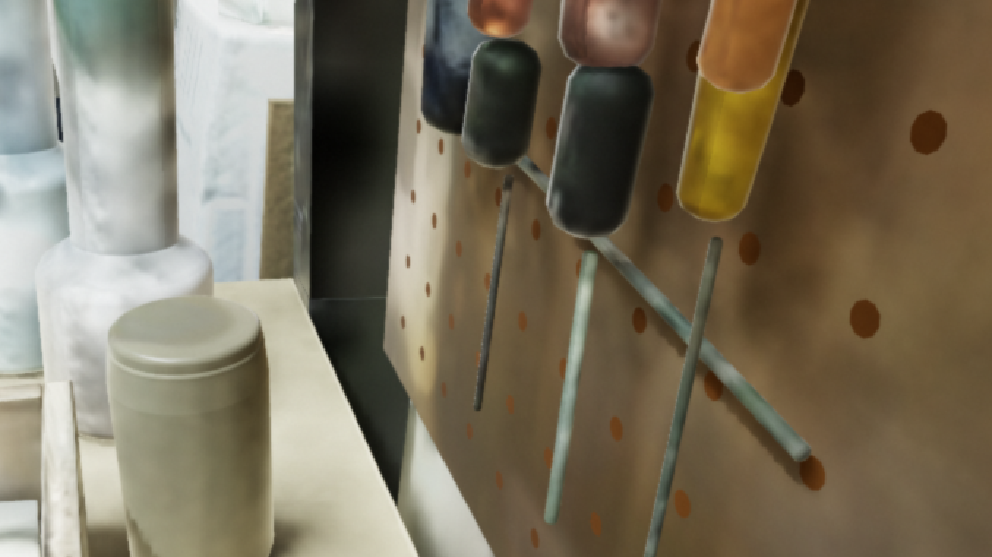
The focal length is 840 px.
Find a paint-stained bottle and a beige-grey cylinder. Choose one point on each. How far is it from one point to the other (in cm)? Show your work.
Paint-stained bottle: at (13, 144), depth ≈ 25.1 cm
Beige-grey cylinder: at (186, 427), depth ≈ 16.9 cm
Offset across the image ≈ 10.9 cm
Depth offset = 25.1 - 16.9 = 8.2 cm
Distance = √(offset across the image² + depth offset²) = √(10.9² + 8.2²) = 13.6 cm
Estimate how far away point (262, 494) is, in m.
0.193
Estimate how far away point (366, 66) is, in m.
0.300
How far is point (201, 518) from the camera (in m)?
0.181
